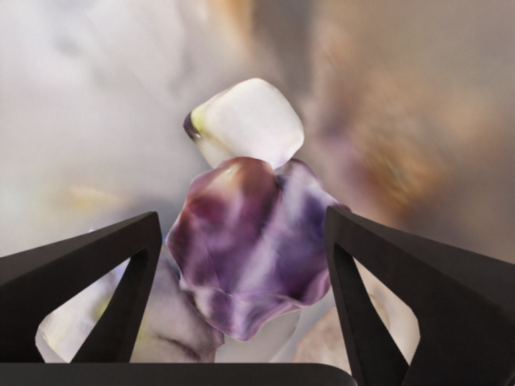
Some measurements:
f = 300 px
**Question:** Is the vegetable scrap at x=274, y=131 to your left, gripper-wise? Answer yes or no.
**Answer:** No.

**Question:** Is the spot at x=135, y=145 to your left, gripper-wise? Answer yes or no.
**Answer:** Yes.

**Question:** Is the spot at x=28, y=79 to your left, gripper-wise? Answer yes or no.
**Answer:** Yes.

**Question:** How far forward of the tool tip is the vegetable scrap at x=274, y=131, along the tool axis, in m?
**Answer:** 0.026 meters.

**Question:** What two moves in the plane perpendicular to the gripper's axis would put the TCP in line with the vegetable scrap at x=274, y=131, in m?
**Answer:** 0.013 meters right / 0.028 meters up.

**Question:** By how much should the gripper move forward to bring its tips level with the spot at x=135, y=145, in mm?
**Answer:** 44 millimeters.

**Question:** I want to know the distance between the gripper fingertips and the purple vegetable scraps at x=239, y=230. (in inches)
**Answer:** 0.4 inches.

